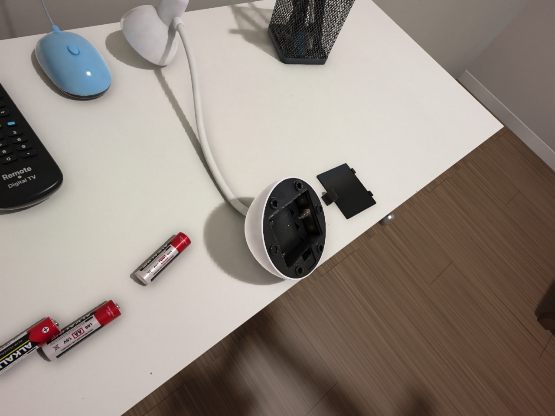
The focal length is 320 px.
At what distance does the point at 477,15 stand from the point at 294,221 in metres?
1.54

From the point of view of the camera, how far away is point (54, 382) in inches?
8.58

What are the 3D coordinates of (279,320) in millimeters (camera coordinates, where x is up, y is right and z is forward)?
(-358, 6, 1030)

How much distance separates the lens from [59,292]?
243mm

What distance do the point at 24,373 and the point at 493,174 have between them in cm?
199.1

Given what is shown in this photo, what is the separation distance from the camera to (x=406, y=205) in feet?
4.66

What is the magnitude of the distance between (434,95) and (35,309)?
566 mm

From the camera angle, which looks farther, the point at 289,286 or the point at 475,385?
the point at 475,385

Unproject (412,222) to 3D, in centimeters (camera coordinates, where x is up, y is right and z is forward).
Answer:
(-6.0, 57.8, 138.6)

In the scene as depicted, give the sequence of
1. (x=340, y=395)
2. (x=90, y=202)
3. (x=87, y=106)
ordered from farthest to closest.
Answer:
(x=340, y=395)
(x=87, y=106)
(x=90, y=202)

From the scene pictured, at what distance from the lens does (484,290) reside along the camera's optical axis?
132.3 cm

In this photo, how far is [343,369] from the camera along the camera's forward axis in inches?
39.99

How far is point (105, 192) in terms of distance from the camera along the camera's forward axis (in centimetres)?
28.9

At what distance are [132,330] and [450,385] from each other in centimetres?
120.3

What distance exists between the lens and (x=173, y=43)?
357mm

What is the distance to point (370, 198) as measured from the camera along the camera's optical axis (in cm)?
37.2

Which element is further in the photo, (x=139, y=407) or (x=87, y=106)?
(x=139, y=407)
